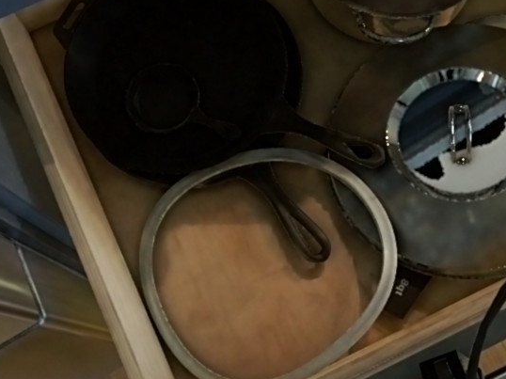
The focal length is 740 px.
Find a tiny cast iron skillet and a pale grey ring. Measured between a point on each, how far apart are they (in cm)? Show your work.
Tiny cast iron skillet: at (177, 97), depth ≈ 86.9 cm
Pale grey ring: at (276, 152), depth ≈ 82.1 cm
Gap across the image ≈ 13.0 cm
Depth gap = 86.9 - 82.1 = 4.8 cm
Total distance = sqrt(gap across the image^2 + depth gap^2) = sqrt(13.0^2 + 4.8^2) = 13.9 cm
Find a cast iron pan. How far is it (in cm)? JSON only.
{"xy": [256, 173], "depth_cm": 82.8}
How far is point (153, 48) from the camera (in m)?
0.893
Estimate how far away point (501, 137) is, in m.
0.763
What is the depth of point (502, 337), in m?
0.534
